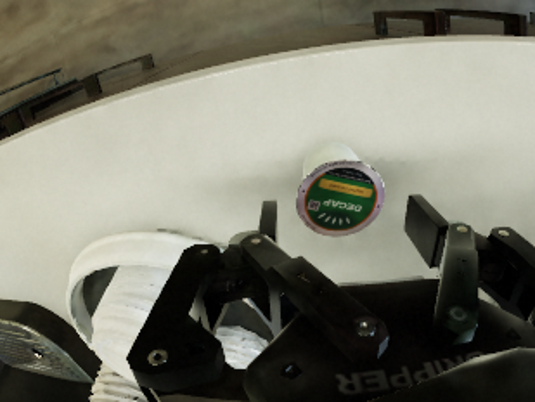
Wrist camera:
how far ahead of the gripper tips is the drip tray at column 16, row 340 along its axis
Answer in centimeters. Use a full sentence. Along the tool axis, the drip tray at column 16, row 340 sits beyond the tool tip by 4.3 cm.
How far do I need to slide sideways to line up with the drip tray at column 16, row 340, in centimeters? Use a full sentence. Measured left/right from the fingertips, the drip tray at column 16, row 340 sits 36.7 cm to the left.
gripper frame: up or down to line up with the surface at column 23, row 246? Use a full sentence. In the end effector's frame, pointing straight at the surface at column 23, row 246 requires the gripper to move down.
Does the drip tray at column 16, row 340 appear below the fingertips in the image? Yes.
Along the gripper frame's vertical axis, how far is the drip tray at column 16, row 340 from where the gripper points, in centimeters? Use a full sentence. The TCP, moving up or down in gripper coordinates to center on the drip tray at column 16, row 340, needs to go 20.6 cm down.
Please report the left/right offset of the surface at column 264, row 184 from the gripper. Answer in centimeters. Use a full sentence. With respect to the gripper tips, the lateral displacement of the surface at column 264, row 184 is 4.3 cm to the left.
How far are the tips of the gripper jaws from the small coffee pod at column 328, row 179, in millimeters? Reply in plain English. Straight-line range from the fingertips to the small coffee pod at column 328, row 179: 17 mm.
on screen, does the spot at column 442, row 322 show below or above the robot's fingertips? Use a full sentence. In the photo, the spot at column 442, row 322 is below the robot's fingertips.
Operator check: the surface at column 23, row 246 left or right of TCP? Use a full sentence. From the hand's current position, the surface at column 23, row 246 is to the left.
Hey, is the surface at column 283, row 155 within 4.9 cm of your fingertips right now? no
